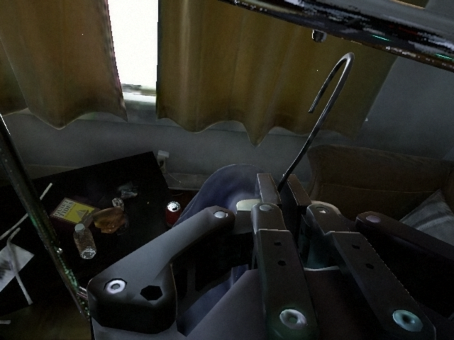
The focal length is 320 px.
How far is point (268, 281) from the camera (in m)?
0.08
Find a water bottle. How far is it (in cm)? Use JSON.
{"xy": [85, 244], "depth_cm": 118.6}
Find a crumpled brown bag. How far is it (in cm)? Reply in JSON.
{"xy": [113, 218], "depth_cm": 132.8}
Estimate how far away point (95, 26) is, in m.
1.18
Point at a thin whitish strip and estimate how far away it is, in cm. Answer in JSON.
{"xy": [22, 287], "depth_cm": 115.2}
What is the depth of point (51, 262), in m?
1.24
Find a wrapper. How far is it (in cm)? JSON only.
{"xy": [130, 190], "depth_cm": 147.8}
